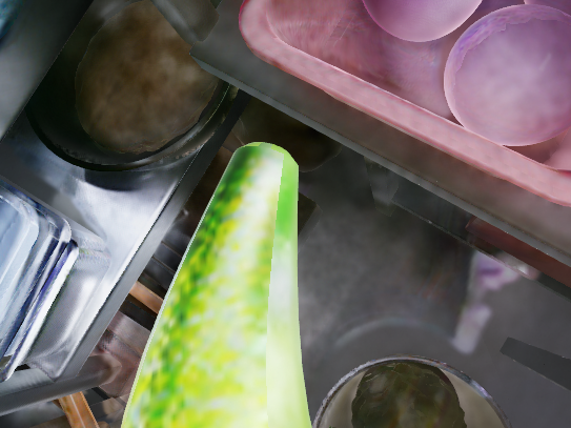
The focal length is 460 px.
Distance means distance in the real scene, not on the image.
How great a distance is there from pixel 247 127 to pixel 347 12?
1.745ft

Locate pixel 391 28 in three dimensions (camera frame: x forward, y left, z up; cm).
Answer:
(26.8, -6.2, 10.8)

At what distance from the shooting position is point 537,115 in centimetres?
21.6

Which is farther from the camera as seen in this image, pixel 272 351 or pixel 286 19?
pixel 286 19

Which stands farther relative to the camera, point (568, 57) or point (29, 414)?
point (29, 414)

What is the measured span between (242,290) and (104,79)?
579mm

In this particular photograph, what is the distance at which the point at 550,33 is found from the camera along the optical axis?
20.7 cm

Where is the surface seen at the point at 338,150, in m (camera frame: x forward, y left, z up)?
(0.834, -0.094, 0.114)

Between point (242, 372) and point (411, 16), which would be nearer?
point (242, 372)

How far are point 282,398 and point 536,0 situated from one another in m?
0.253

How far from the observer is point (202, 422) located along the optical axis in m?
0.073

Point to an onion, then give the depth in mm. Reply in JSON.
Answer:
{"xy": [491, 86], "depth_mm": 218}

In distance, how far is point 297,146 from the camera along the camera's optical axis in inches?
31.65

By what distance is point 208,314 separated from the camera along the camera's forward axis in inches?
3.24

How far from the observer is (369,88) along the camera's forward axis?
8.51 inches

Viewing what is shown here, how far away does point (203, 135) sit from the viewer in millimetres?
535

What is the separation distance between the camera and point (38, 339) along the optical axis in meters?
0.515
